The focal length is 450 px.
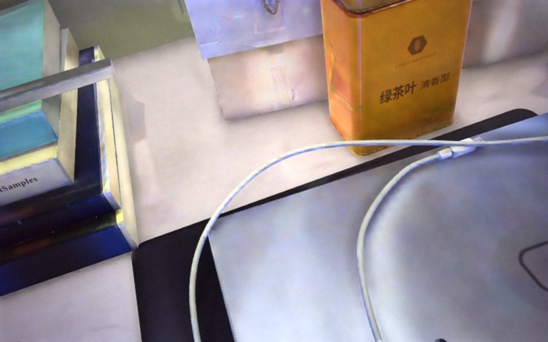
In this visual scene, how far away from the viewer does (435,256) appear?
245 millimetres

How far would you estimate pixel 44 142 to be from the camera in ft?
0.947

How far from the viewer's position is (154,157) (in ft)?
1.244

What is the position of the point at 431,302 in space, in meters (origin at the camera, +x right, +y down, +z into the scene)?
(0.079, 0.066, 0.227)

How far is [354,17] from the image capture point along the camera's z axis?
26.5 centimetres

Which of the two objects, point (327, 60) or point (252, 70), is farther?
point (252, 70)

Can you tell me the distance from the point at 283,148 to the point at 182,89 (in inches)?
5.63

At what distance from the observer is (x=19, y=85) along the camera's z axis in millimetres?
289

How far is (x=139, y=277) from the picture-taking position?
0.957 ft

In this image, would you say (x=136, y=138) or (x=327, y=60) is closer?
(x=327, y=60)

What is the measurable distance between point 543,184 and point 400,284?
111mm

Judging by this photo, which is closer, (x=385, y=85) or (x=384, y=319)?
(x=384, y=319)

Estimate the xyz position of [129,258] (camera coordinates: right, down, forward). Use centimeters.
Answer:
(-9.8, 6.0, 30.8)

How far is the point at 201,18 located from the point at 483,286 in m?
0.252

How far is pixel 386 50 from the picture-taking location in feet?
0.933

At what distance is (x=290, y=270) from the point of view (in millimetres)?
252

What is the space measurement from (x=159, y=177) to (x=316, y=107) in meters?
0.145
